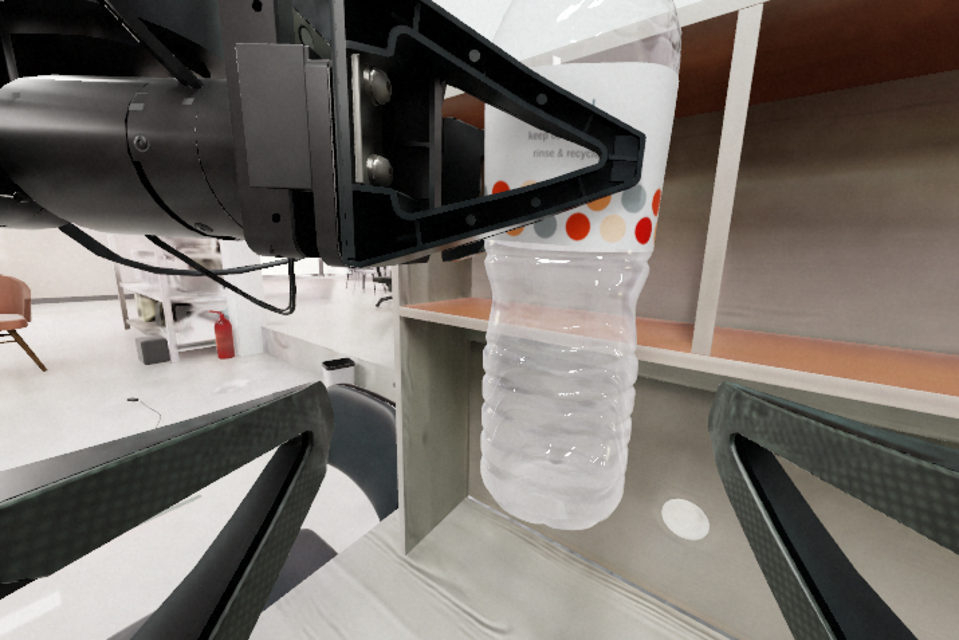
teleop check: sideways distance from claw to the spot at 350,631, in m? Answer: Maybe 0.176 m left.
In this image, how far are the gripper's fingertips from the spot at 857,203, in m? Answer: It's 0.350 m.
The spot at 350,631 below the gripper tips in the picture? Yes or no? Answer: Yes.
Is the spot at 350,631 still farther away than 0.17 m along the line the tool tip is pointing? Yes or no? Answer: No
